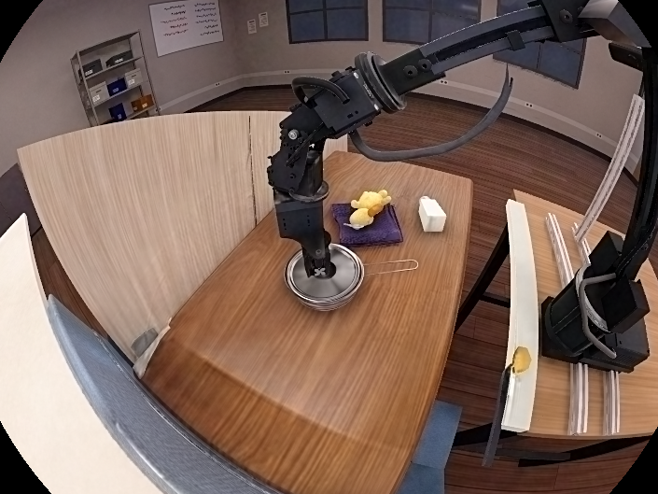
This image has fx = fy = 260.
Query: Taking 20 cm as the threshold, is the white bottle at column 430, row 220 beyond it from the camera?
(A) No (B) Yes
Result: B
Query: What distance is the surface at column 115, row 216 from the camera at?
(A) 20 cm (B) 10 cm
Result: A
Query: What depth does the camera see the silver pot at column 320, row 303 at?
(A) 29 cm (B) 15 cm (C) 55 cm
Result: A
